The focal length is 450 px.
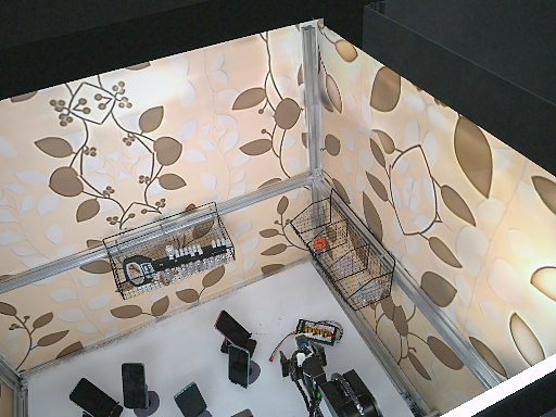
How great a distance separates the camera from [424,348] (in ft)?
4.21

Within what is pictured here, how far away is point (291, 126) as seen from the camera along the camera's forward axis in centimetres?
140.8

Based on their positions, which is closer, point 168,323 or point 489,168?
point 489,168

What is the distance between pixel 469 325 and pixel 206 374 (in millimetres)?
866

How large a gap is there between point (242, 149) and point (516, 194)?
2.720 feet

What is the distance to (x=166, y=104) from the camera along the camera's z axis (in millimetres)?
1204

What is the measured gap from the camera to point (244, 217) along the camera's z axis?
1.57 m

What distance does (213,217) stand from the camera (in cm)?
146.2

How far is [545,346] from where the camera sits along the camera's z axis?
0.81 meters

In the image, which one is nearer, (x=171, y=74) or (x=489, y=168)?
(x=489, y=168)

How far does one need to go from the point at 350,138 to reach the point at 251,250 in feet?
2.07

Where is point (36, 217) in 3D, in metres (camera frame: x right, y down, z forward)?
(-0.669, 0.026, 1.239)

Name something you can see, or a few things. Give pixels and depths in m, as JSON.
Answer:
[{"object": "purple-grey phone stand", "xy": [150, 409], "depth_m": 1.410}, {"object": "black phone", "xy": [138, 395], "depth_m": 1.360}]

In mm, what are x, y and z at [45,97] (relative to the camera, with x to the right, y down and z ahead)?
(-555, -265, 1066)

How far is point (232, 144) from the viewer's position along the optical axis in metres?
1.36

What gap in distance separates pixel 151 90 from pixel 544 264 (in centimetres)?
96.7

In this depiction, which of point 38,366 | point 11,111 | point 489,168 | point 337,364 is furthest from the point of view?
point 38,366

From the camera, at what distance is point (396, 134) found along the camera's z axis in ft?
3.40
